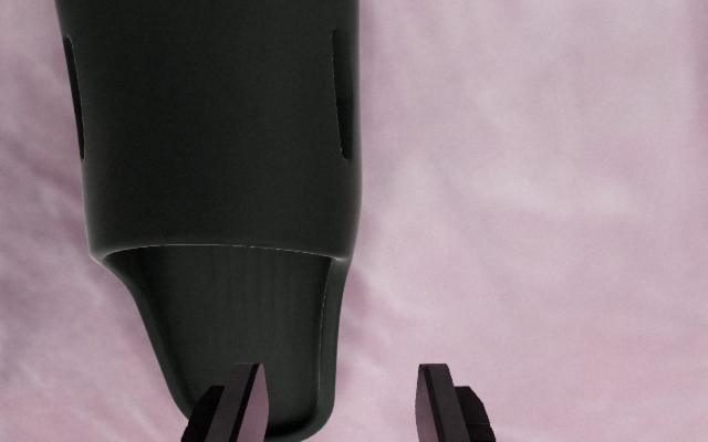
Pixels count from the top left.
how much sideways and how much vertical for the gripper to target the spot at pixel (572, 411)
Reply in plain English.

Adjust 129 mm right and 113 mm down.

Operator question: is the spot at pixel (580, 387) to the gripper's left in this view? Answer yes or no.

No

Do I correct left or right to get aligned with the spot at pixel (486, 229)? Reply in plain English.

The spot at pixel (486, 229)? right.

How far forward along the tool axis does the spot at pixel (580, 387) sit relative to the gripper's fingertips? Reply in plain English.

Estimated 86 mm.

